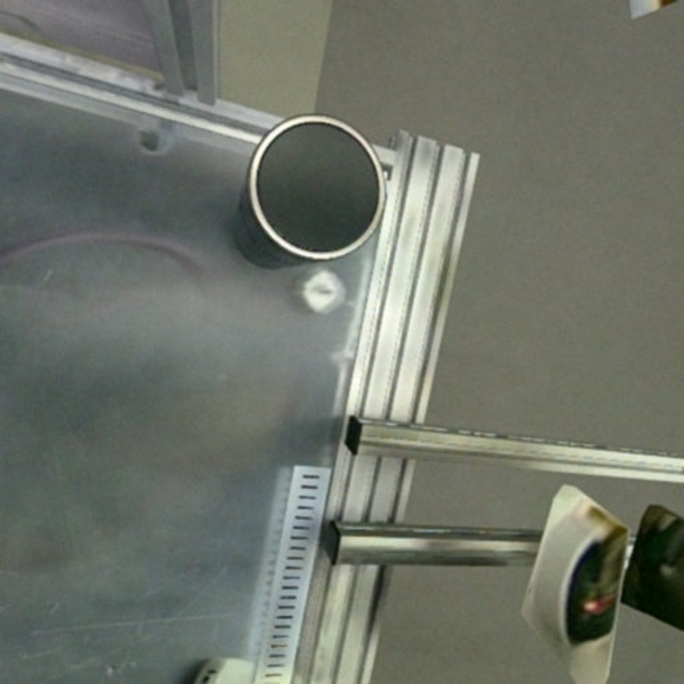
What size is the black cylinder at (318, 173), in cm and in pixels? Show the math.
True size ≈ 7.4 cm
Opposite edges: (294, 265), (334, 117)
Apparent size = √((334 − 294)² + (265 − 117)²) = 153 px
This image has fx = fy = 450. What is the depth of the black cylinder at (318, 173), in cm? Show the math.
Depth = focal length × true size / apparent size = 450 × 7.4 / 153 = 21.8 cm
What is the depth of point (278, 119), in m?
0.407
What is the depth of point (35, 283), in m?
0.374
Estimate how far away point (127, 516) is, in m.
0.418
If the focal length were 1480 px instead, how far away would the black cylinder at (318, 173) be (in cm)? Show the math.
Depth = focal length × true size / apparent size = 1480 × 7.4 / 153 = 71.6 cm
